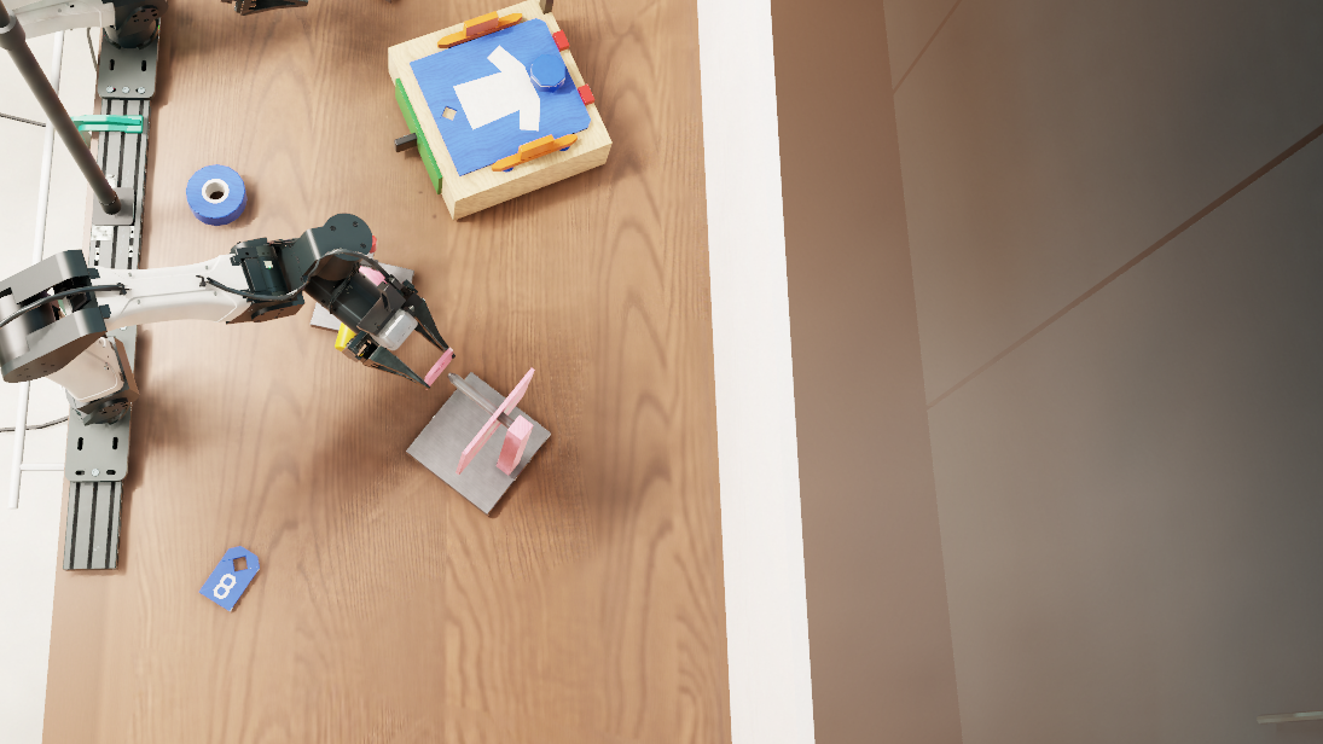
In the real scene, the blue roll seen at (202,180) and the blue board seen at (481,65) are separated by 0.4 m, point to point.
